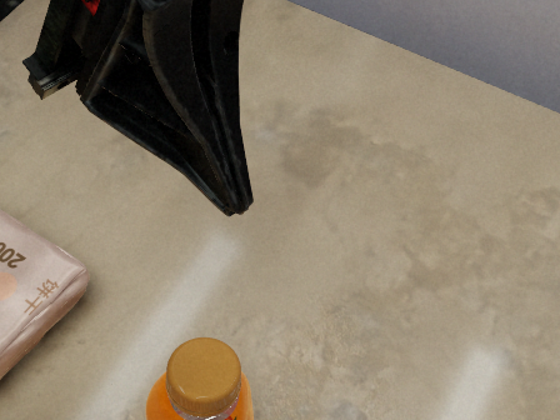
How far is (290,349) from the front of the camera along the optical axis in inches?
25.47

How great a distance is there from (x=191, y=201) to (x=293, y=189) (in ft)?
0.258

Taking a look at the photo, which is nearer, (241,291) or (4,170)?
(241,291)

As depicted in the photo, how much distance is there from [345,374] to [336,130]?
221 mm

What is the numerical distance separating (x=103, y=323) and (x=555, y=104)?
0.456 meters

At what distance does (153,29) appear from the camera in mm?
338

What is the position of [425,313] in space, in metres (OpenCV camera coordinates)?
(0.104, 0.074, 0.672)

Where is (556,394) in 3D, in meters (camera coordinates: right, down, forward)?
(0.189, 0.126, 0.640)

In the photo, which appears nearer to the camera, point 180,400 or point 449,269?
point 180,400

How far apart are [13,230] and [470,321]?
325mm

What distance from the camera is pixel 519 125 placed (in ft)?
2.591

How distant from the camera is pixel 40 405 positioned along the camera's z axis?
0.610 m

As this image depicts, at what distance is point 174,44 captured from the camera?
1.163 ft

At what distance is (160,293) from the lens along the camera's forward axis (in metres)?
0.667

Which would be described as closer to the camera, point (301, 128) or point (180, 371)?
point (180, 371)

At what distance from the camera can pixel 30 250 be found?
64.2 cm

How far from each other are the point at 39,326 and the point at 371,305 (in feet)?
0.751

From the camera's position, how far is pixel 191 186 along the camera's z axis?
72.6 centimetres

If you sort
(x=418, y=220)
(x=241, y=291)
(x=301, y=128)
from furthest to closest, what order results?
(x=301, y=128) → (x=418, y=220) → (x=241, y=291)

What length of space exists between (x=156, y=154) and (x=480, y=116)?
44.0 cm

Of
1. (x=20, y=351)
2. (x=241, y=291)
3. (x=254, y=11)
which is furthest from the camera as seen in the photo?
(x=254, y=11)

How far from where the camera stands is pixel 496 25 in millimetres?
823

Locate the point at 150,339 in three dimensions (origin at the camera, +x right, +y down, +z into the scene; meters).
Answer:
(-0.088, 0.088, 0.644)
